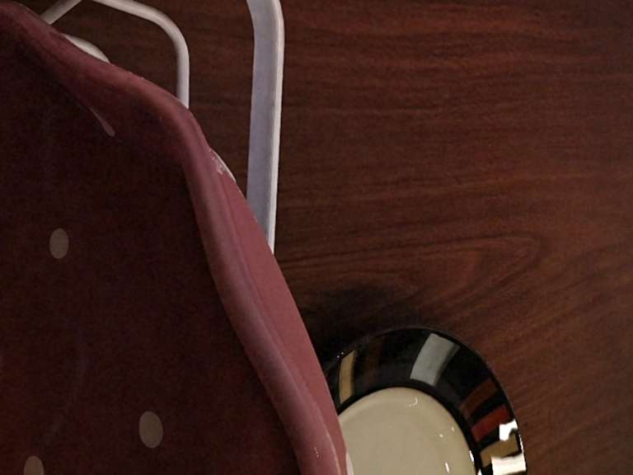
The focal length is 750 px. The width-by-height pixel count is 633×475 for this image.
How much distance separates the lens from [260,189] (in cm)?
19.1

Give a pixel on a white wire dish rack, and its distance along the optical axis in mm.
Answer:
(264, 97), 194 mm

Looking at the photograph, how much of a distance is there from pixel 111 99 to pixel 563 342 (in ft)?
1.580

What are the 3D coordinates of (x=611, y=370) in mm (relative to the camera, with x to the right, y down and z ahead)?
(231, 104, 590)

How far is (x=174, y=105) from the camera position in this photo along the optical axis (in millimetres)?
102

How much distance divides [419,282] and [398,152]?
73 mm

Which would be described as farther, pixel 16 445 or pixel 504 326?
pixel 504 326

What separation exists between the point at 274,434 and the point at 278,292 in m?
0.020

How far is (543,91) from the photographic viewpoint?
531 mm

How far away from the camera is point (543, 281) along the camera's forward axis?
1.707ft

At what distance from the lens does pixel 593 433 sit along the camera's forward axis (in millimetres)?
563

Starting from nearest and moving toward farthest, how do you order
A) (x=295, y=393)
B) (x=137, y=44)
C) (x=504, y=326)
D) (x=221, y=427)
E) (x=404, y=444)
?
(x=295, y=393), (x=221, y=427), (x=137, y=44), (x=404, y=444), (x=504, y=326)

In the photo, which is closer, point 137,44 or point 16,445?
point 16,445

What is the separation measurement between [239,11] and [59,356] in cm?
23.7

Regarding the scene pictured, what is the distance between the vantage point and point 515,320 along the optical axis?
492 millimetres

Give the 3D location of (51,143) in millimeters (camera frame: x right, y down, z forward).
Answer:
(-50, -18, 142)

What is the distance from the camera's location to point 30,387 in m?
0.139

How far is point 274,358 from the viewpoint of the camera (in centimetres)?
8.8
